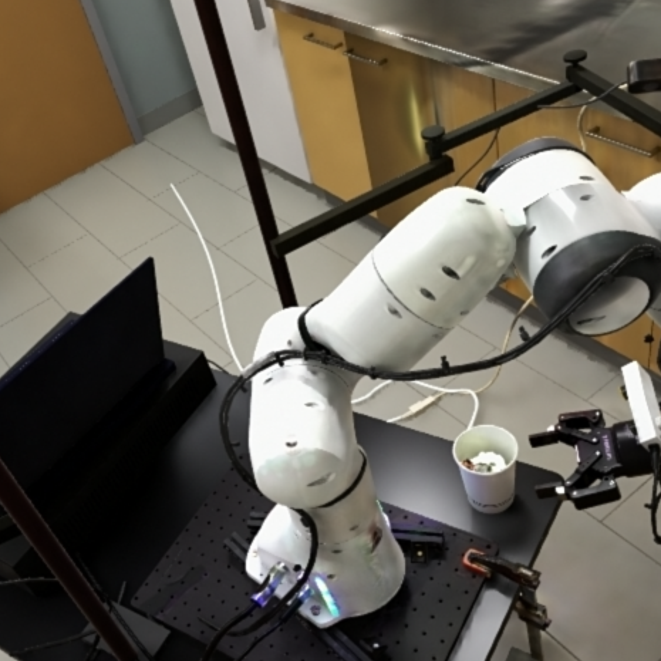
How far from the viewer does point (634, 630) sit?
5.882ft

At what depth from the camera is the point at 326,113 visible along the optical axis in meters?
2.858

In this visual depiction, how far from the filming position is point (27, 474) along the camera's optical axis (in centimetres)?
122.7

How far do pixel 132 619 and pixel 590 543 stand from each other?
3.976ft

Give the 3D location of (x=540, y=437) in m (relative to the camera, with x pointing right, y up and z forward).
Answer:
(0.299, -0.152, 1.181)

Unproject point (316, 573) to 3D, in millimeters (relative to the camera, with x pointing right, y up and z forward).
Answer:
(-18, -303, 1014)

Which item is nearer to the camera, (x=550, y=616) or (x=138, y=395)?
(x=138, y=395)

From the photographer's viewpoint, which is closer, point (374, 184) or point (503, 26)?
point (503, 26)

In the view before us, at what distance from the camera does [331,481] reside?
0.799 meters

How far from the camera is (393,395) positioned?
2.447 m

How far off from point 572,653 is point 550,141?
53.12 inches

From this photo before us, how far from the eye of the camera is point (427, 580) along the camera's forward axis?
1.121 m

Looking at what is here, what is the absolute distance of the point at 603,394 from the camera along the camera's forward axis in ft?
7.554

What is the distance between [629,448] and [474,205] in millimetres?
514

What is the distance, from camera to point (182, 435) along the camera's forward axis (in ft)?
4.703

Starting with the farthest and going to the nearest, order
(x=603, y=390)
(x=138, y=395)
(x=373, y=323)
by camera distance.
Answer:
(x=603, y=390) > (x=138, y=395) > (x=373, y=323)

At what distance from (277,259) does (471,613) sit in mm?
583
